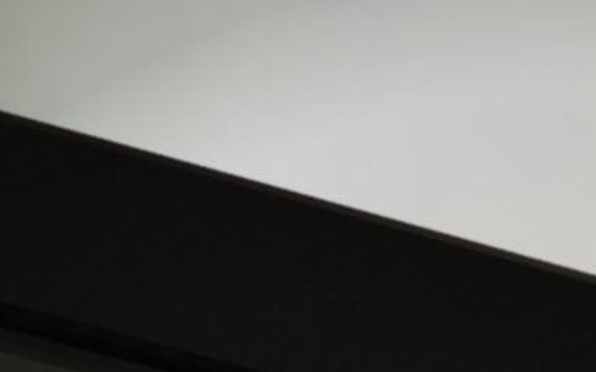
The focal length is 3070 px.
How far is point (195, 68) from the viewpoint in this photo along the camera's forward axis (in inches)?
100.40

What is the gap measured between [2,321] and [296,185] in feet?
2.380

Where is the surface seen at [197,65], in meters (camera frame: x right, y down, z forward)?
(-0.084, -0.101, 2.551)

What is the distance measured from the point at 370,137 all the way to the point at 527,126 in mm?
140

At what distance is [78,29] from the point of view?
2533mm

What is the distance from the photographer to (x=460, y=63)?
2609 millimetres

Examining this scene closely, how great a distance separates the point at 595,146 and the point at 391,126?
18.1 centimetres

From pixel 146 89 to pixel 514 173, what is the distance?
0.322 meters

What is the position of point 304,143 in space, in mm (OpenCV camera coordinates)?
(5, -36, 2558)

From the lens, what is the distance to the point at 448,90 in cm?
260.0

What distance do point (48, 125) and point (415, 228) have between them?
12.63 inches

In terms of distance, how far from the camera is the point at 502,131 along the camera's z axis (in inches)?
102.50

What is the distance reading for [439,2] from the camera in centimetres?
261.8

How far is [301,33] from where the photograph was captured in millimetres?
2580

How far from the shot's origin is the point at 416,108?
8.496 ft

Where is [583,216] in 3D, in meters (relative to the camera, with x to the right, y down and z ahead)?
(0.242, 0.026, 2.603)

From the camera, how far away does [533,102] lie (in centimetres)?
261.7

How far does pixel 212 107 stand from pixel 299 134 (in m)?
0.077
